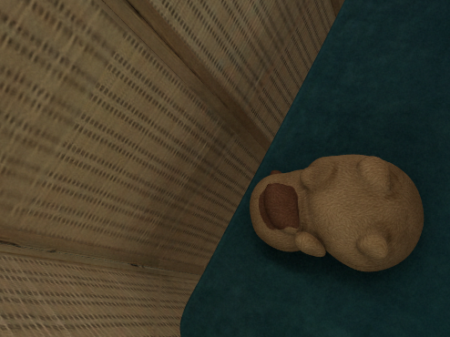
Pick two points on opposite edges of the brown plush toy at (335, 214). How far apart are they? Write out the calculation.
Actual span ≈ 12.4 cm
Edge pixels: (327, 250), (351, 154)
Apparent span = √((351 - 327)² + (250 - 154)²) = 99 px
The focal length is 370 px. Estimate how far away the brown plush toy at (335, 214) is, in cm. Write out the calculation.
Distance from the camera = focal length · actual span / apparent span = 370 · 12.4 / 99 = 46.3 cm
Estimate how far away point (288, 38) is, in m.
1.069
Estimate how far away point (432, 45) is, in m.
0.562
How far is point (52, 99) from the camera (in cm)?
65.0
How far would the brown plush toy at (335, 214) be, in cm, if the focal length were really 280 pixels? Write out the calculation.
Distance from the camera = focal length · actual span / apparent span = 280 · 12.4 / 99 = 35.1 cm
